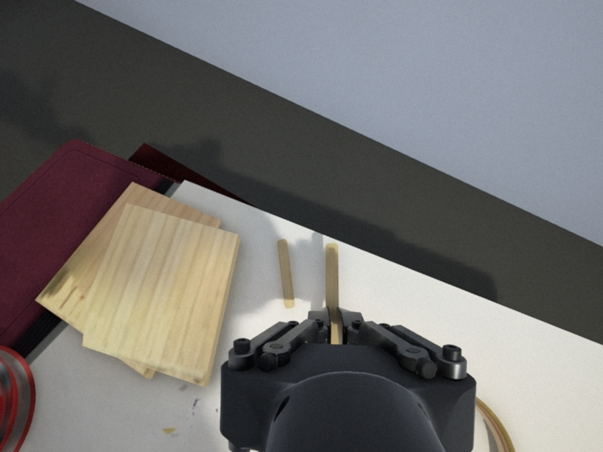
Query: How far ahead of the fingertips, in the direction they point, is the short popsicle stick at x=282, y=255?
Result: The fingertips would draw even with the short popsicle stick at x=282, y=255 after a forward move of 4 centimetres.
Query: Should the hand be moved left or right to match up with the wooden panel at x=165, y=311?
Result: Relative to the end effector, the wooden panel at x=165, y=311 falls on the left.
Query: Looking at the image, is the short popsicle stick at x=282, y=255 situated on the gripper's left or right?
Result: Horizontally, the short popsicle stick at x=282, y=255 is offset from the gripper to the left.
